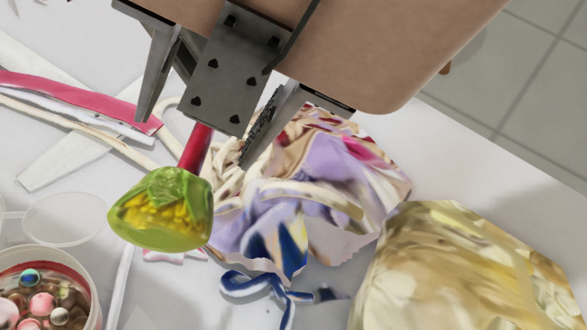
The straight-line distance between the surface at (79, 134) and the surface at (324, 101) is 0.429 m.
The camera is separated from the surface at (142, 3) by 0.275 m.
Depth comparison of the surface at (159, 18) and the surface at (79, 134): the farther is the surface at (79, 134).
